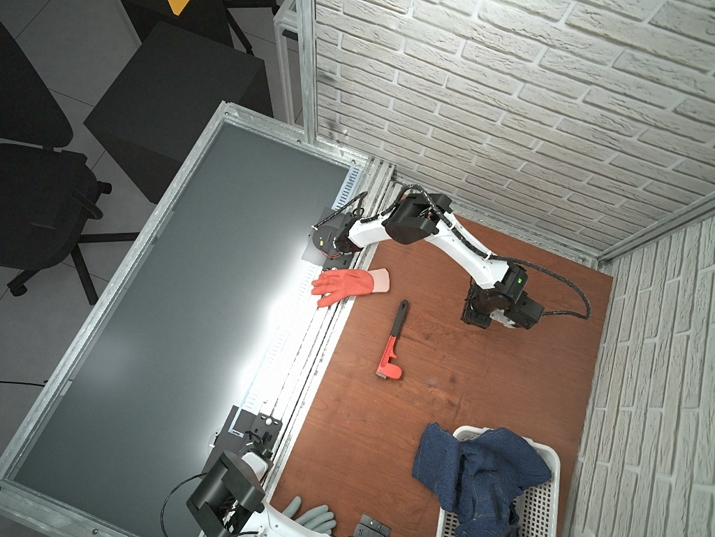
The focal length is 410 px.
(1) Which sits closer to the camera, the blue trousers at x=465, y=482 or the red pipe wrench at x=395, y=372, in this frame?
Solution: That's the blue trousers.
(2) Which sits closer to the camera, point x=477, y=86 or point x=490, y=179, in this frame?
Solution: That's point x=477, y=86.
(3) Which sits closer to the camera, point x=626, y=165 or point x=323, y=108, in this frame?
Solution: That's point x=626, y=165.
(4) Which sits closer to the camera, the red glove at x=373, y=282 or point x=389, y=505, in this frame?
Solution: That's point x=389, y=505.
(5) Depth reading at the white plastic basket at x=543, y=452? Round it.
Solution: 101 centimetres from the camera.
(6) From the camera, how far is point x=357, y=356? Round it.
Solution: Approximately 113 centimetres.
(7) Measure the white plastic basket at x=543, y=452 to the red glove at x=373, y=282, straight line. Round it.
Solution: Just about 60 centimetres.
